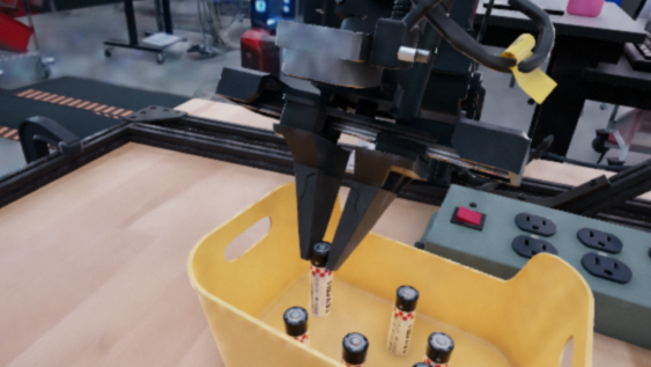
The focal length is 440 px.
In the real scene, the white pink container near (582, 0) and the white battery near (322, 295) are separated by 85.4 cm, point to point.
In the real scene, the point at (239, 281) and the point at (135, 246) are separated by 13.8 cm, point to point.
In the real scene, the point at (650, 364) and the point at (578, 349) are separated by 13.8 cm, point to point.
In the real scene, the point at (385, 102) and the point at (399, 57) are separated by 4.8 cm, point to point.
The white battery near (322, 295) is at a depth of 26.4 cm.
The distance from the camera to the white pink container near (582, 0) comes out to 82.6 cm.
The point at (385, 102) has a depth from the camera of 22.4 cm.
